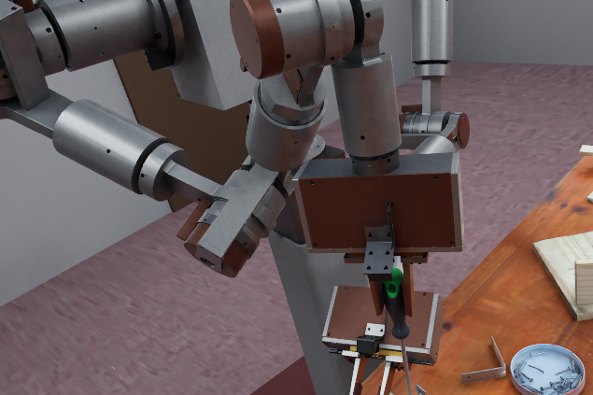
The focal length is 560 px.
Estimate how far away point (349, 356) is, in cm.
74.1
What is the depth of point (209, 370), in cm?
212.7
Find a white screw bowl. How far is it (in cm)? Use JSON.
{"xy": [556, 363], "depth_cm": 78.1}
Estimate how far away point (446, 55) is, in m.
1.089
